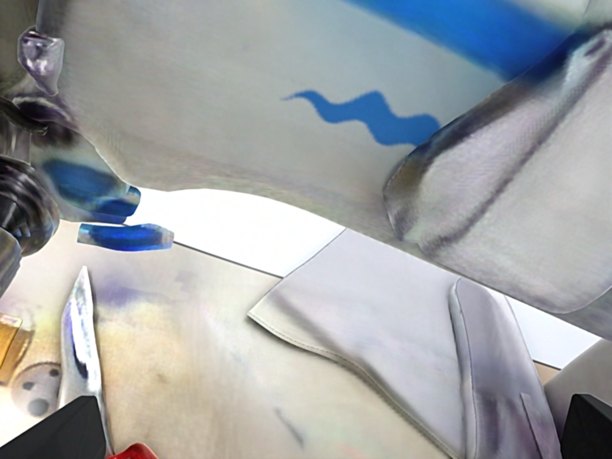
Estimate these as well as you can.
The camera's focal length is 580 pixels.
**Question:** Which is in closer range of the fingertips, the grey cloth at 348,293 or the spot at pixel 582,259?
**Answer:** The spot at pixel 582,259

**Question:** how far to the spot at pixel 594,273 from gripper tips in each direction
**Answer:** Right 5.9 cm, up 1.6 cm and forward 2.9 cm

**Question:** Estimate how far the spot at pixel 114,20 sits to the left or right of the gripper tips.
**Answer:** Left 4.0 cm

**Question:** Do the fingers need to come up or go down in the wrist cam's view to aim at the spot at pixel 114,20?
**Answer:** Up

